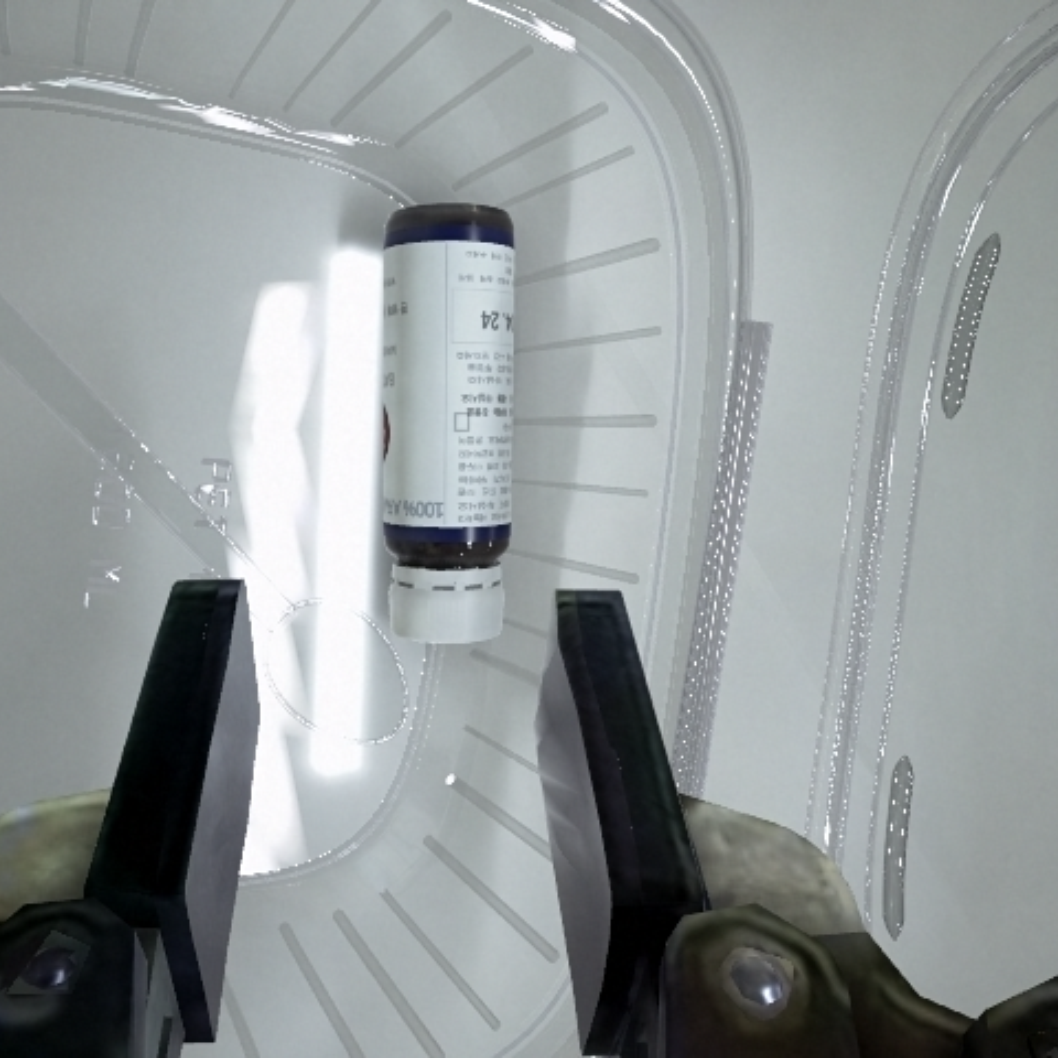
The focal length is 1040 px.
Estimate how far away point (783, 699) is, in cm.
25.0
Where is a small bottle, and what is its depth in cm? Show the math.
Location: (470, 338)
Edges: (449, 202), (449, 568)
Size in the image = 568 − 202 = 366 px
Physical size ≈ 6.4 cm
Distance = focal length × physical size / size in the image = 1040 × 6.4 / 366 = 18.2 cm
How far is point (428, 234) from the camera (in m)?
0.18
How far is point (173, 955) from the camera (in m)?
0.08
